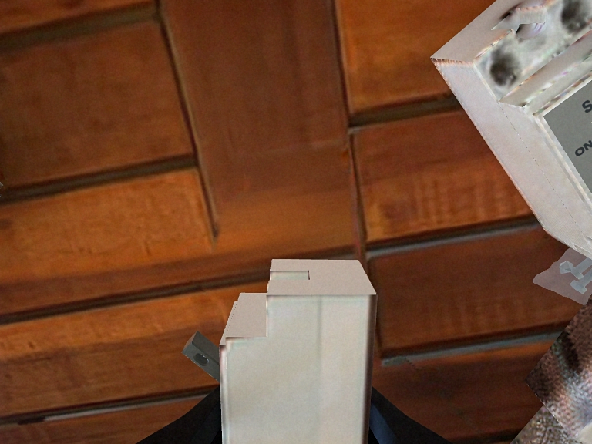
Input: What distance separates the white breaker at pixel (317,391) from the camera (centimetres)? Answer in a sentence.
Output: That's 13.3 cm.
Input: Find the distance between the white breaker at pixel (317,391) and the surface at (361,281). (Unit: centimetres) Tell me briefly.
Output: About 3.7 cm apart.
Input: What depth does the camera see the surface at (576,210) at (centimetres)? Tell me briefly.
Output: About 12.4 cm.
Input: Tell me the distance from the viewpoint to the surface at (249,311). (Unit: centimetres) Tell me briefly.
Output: Looks like 14.5 cm.
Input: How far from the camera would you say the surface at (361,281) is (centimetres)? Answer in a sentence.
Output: The surface at (361,281) sits about 13.4 cm away.
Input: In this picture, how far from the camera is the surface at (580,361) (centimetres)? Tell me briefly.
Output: 16.6 cm or so.
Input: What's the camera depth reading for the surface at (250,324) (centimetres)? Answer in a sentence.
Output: The depth is 13.5 cm.
